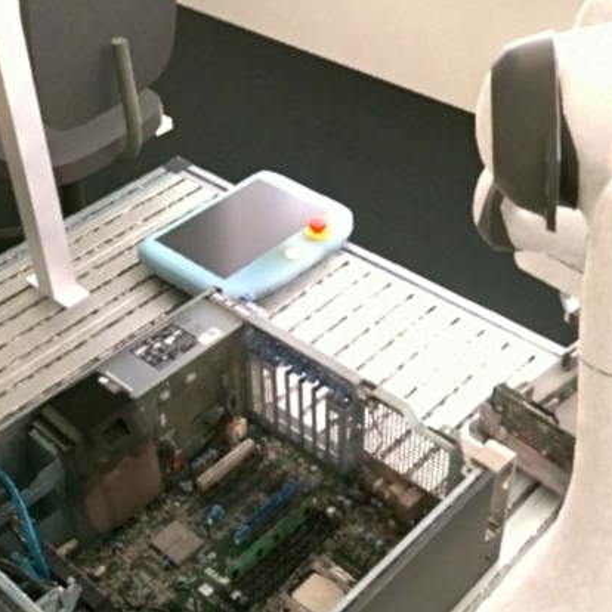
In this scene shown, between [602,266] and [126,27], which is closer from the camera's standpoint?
[602,266]

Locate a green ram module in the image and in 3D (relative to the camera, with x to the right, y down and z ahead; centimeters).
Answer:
(259, 553), at (-4.9, 26.0, 104.5)

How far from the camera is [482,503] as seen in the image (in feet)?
3.155

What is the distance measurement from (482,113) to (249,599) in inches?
23.72

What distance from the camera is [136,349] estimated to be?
1105 mm

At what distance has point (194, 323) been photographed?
3.736ft

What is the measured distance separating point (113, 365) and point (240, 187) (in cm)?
57.7

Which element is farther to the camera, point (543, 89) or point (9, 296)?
point (9, 296)

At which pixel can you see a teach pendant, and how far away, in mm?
(203, 244), 1473 mm

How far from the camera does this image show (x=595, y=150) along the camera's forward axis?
557 mm

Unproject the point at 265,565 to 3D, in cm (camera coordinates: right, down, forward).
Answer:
(-4.3, 27.4, 105.1)

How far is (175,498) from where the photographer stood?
3.693ft

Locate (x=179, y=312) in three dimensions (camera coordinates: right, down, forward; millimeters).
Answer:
(-145, 8, 1149)

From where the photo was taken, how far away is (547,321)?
2666 mm

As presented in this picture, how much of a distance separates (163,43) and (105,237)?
3.531ft

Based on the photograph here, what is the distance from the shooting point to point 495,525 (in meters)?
1.044

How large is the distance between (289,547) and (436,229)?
2.032 meters

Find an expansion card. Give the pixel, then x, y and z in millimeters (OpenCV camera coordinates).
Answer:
(513, 410), at (240, 121, 1166)

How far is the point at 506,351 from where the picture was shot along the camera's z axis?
1.344m
